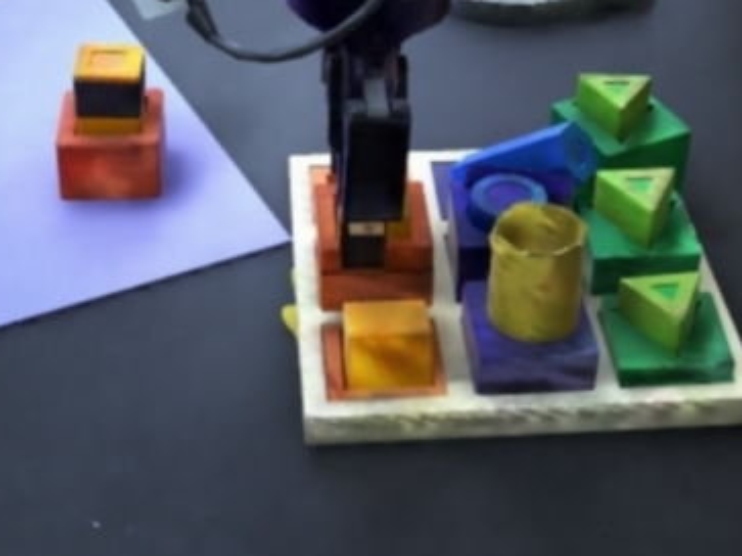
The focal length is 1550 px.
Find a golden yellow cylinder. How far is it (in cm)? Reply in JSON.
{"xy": [532, 297], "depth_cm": 68.8}
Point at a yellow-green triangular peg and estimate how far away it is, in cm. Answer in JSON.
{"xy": [630, 107], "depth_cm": 81.2}
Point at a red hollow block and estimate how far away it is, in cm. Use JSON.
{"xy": [146, 152], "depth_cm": 83.1}
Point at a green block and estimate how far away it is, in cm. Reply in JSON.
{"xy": [634, 358], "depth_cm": 72.0}
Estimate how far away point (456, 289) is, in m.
0.76
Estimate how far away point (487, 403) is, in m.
0.70
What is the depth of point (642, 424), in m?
0.72
